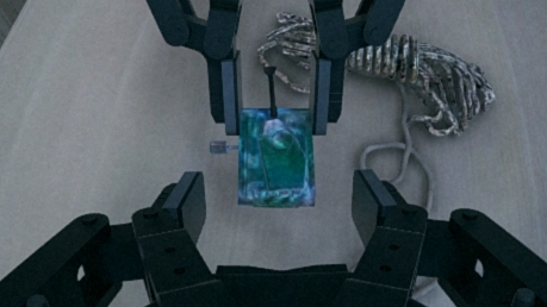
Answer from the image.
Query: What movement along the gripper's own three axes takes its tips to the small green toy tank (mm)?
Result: right by 2 / up by 18 / forward by 16
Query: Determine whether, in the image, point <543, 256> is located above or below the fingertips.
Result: below
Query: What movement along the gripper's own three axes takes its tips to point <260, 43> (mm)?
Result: left by 14 / up by 55 / forward by 207
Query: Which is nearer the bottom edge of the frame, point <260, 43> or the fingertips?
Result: the fingertips
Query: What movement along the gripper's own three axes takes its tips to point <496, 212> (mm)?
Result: right by 179 / down by 67 / forward by 104
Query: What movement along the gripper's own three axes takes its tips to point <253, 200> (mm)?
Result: left by 11 / down by 8 / forward by 13
